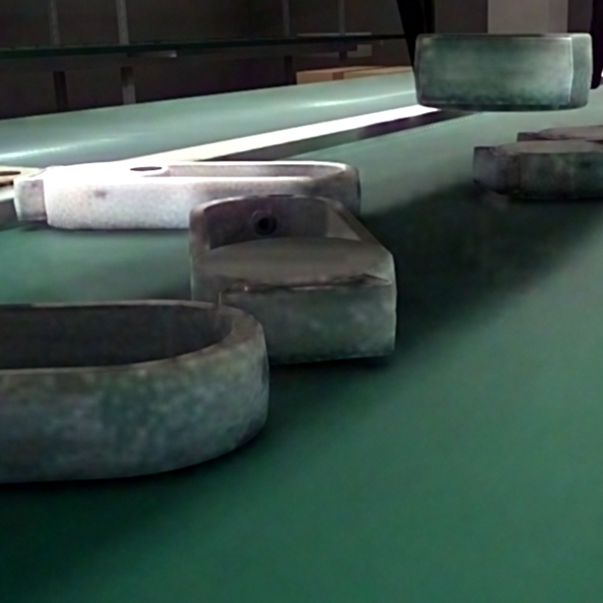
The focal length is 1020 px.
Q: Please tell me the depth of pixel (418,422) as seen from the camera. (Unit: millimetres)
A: around 211mm
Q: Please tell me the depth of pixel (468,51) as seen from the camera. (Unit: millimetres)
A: around 276mm
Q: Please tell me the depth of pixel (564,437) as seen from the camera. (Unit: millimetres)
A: around 199mm
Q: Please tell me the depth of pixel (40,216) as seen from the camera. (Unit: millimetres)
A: around 439mm
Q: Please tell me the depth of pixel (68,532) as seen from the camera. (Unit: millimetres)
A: around 173mm
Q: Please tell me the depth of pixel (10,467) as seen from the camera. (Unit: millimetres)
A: around 189mm
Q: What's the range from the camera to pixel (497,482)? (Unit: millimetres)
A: around 181mm
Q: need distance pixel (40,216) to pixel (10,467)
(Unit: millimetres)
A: around 264mm
